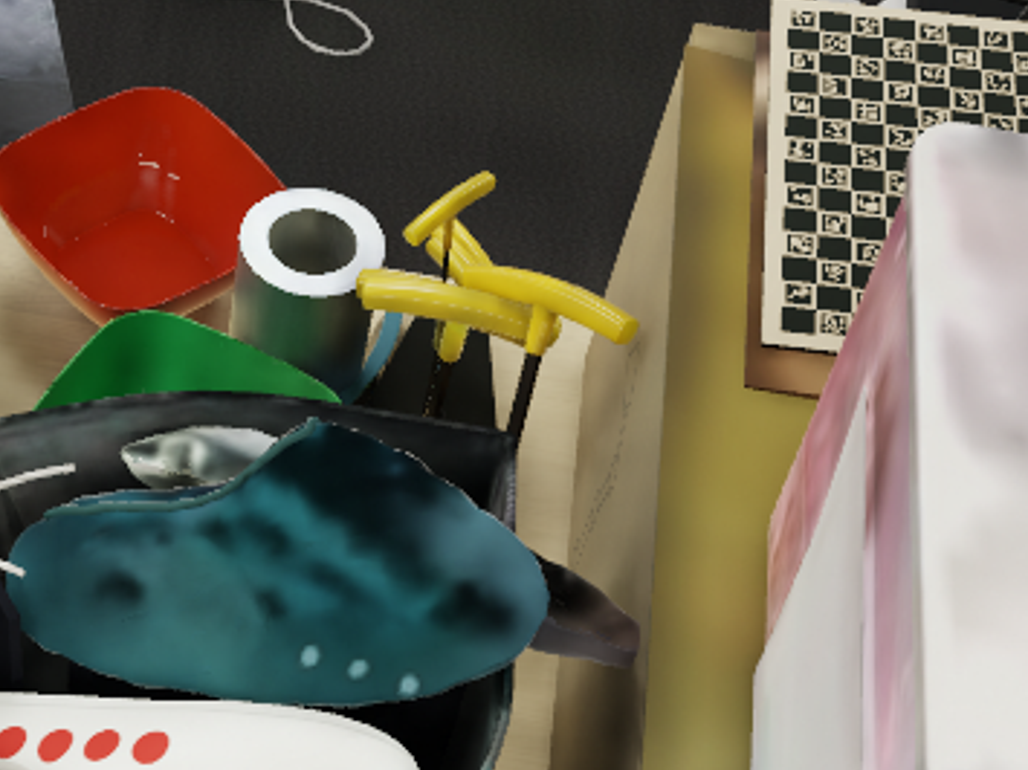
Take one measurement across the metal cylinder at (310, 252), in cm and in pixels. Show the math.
Physical size ~ 12.3 cm
Endpoints: (289, 364), (322, 191)
Apparent size = sqrt((322 - 289)**2 + (364 - 191)**2) = 176 px
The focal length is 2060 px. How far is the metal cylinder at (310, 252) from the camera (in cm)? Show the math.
Depth = focal length * physical size / apparent size = 2060 * 12.3 / 176 = 144.0 cm
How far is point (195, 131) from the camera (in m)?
1.605
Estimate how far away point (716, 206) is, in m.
1.226
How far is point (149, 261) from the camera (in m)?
1.607
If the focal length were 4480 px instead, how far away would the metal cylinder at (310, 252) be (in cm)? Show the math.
Depth = focal length * physical size / apparent size = 4480 * 12.3 / 176 = 313.1 cm
